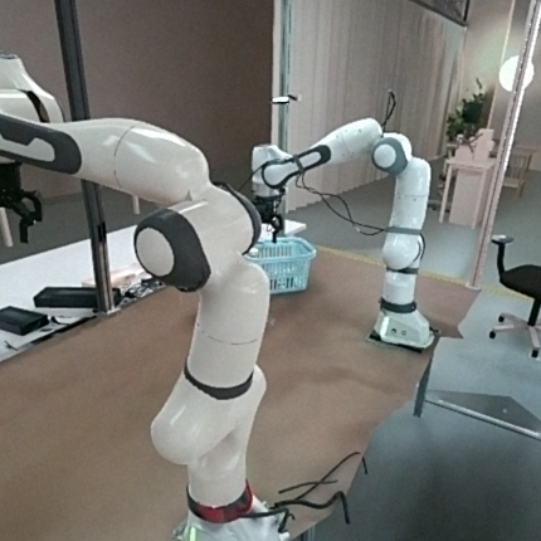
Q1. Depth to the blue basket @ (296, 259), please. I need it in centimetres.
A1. 207

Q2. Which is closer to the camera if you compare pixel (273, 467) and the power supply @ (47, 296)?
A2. pixel (273, 467)

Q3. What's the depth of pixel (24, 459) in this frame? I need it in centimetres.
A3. 124

